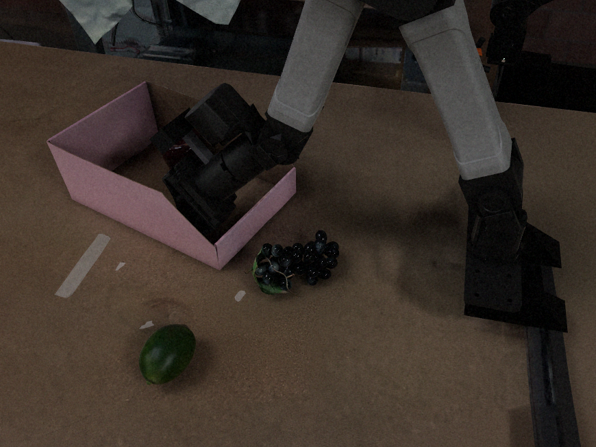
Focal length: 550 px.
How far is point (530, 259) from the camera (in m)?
0.787
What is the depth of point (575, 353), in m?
0.723
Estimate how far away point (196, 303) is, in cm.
76.4
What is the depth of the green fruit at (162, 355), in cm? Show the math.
Real size ≈ 7.2 cm
Edges: (139, 367), (195, 339)
Apparent size = √((195 − 139)² + (367 − 339)²) = 63 px
Depth = focal length × real size / apparent size = 550 × 7.2 / 63 = 62.9 cm
